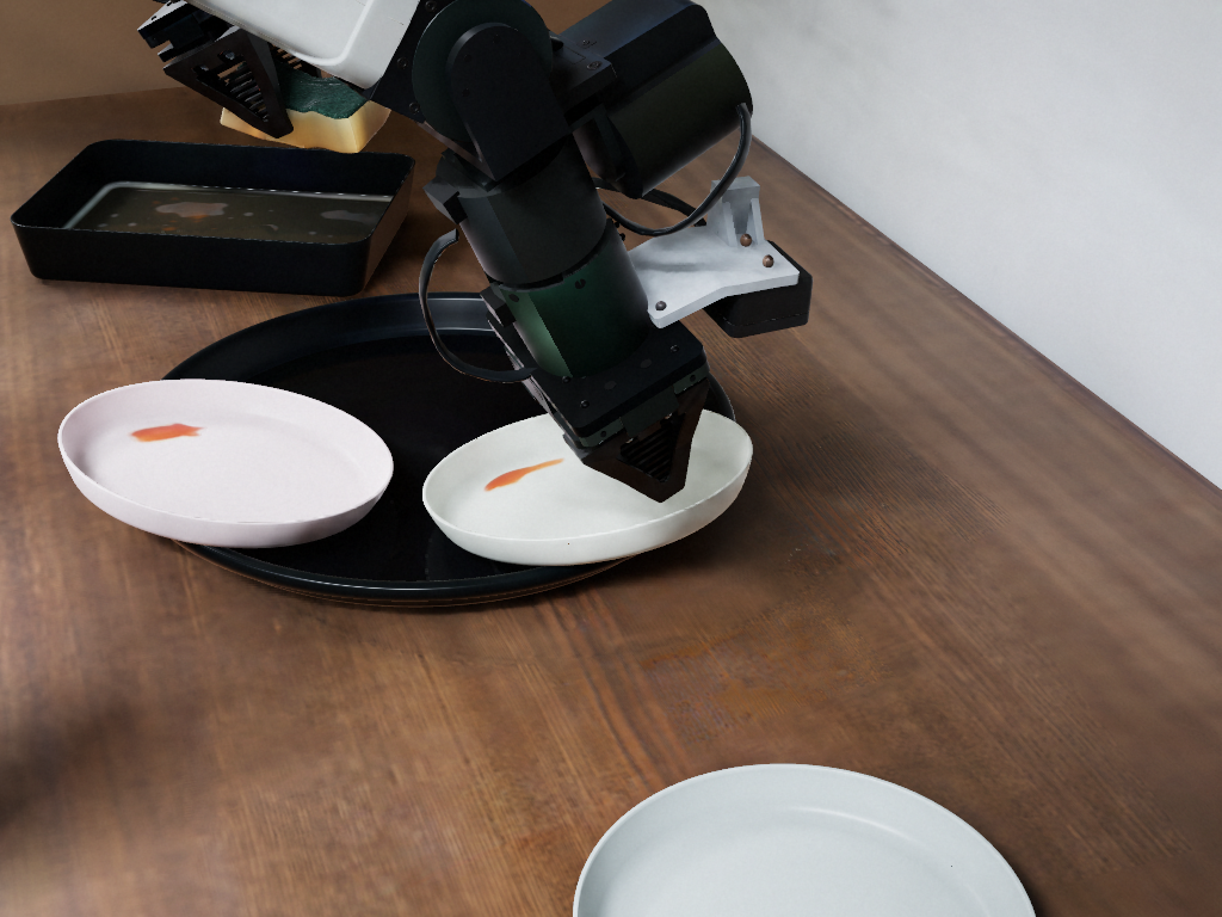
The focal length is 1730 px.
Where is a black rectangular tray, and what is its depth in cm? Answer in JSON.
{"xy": [240, 219], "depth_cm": 133.9}
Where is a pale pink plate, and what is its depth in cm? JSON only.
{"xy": [147, 466], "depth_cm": 97.5}
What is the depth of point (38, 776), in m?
0.79
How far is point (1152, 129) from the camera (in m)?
1.02
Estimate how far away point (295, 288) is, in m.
1.23
